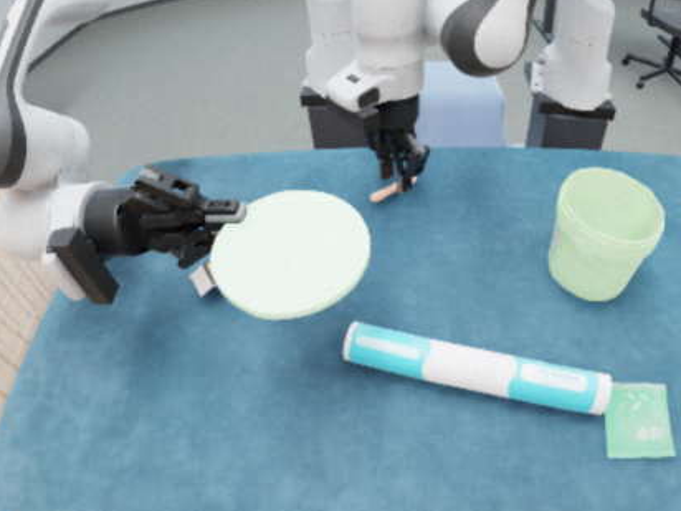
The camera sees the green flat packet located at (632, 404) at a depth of 429mm.
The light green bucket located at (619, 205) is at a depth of 545mm.
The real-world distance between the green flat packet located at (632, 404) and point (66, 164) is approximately 706mm.
